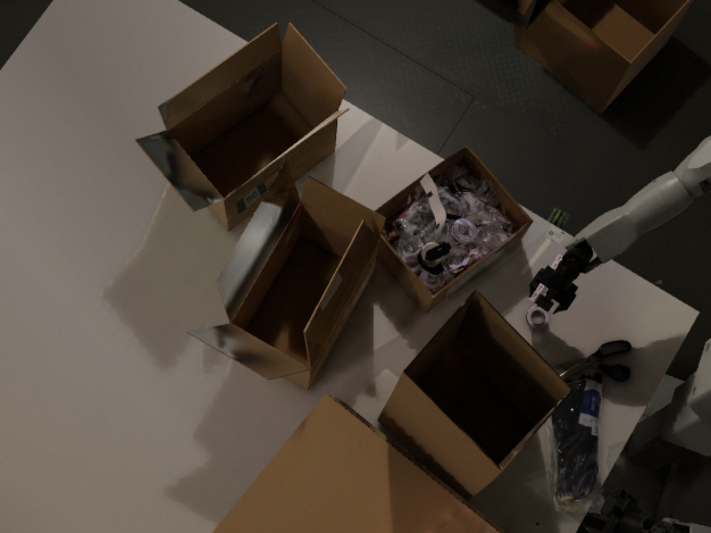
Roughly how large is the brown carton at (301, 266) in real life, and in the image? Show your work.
Real span ≈ 49.7 cm
Endpoints: (244, 365), (343, 194)
Apparent span = √((343 - 244)² + (365 - 194)²) = 198 px
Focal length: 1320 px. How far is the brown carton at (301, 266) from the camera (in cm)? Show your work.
Depth = focal length × real span / apparent span = 1320 × 49.7 / 198 = 331.3 cm
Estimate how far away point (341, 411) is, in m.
3.386
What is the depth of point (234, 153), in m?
3.714
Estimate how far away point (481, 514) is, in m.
3.368
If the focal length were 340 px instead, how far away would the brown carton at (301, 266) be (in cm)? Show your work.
Depth = focal length × real span / apparent span = 340 × 49.7 / 198 = 85.3 cm
